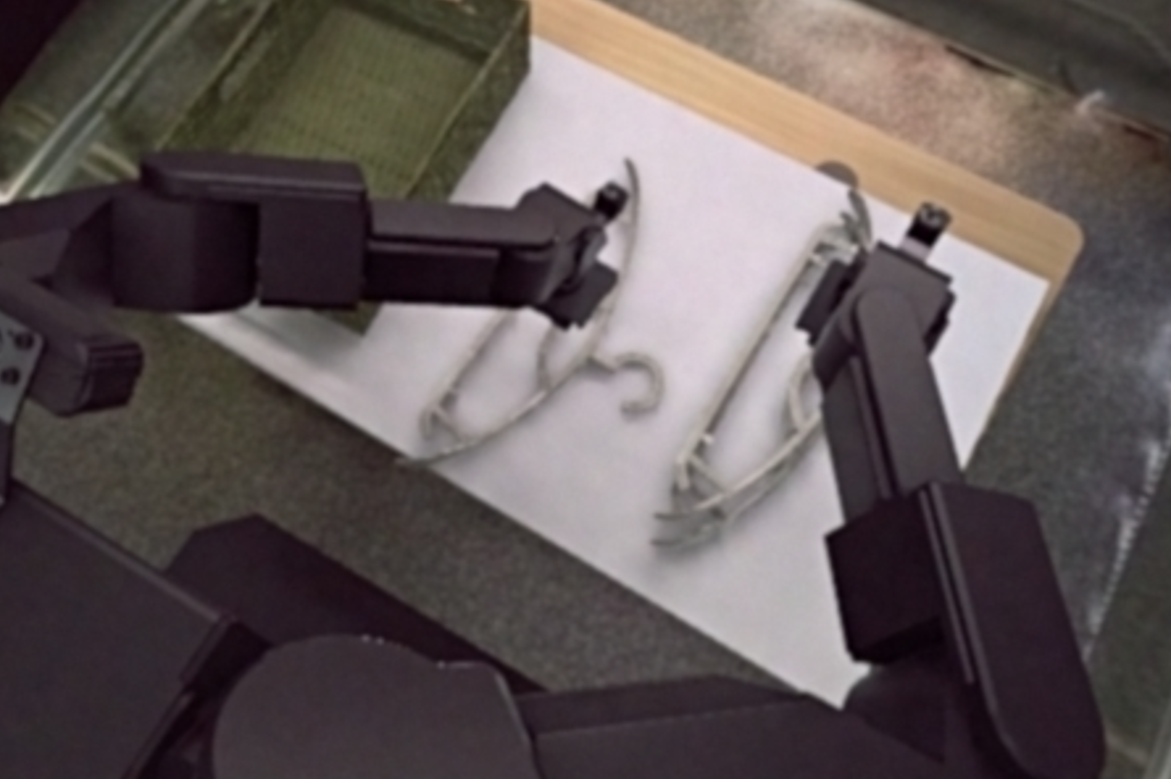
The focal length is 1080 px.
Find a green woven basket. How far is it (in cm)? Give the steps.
Pixel: (382, 48)
Endpoints: (242, 33), (491, 133)
Size in pixels = sqrt((491 - 242)^2 + (133 - 33)^2) = 268 px
True size: about 28.6 cm
Depth = focal length * true size / size in pixels = 1080 * 28.6 / 268 = 115.3 cm
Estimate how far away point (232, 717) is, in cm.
39.7
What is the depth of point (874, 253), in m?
0.750
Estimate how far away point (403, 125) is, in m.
1.228
